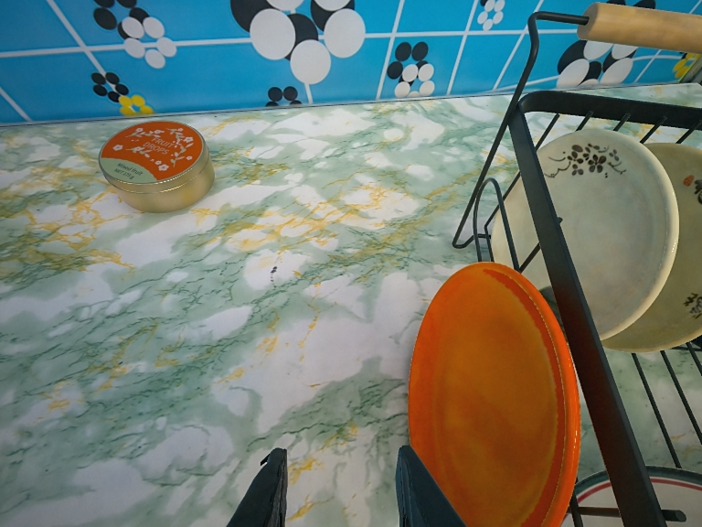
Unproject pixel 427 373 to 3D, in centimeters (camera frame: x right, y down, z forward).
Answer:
(5.8, 8.3, 25.4)

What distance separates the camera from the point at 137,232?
32.3 cm

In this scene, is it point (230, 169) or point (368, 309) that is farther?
point (230, 169)

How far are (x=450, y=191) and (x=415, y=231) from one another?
0.260ft

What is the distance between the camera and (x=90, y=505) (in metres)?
0.208

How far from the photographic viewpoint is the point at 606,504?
0.587ft

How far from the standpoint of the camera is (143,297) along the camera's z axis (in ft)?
0.940

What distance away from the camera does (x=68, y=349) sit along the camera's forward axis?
0.258m

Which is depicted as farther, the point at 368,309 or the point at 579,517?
the point at 368,309

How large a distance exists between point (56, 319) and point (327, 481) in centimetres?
24.8

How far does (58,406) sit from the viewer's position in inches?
9.31

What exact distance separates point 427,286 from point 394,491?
16.5cm

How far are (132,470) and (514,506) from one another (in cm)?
22.9

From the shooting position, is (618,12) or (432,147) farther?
(432,147)

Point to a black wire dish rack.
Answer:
(627, 471)

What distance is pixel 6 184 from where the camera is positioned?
0.342m

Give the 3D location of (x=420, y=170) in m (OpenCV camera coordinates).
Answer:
(0.084, -0.112, 0.406)

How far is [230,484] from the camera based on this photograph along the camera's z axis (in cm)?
22.0
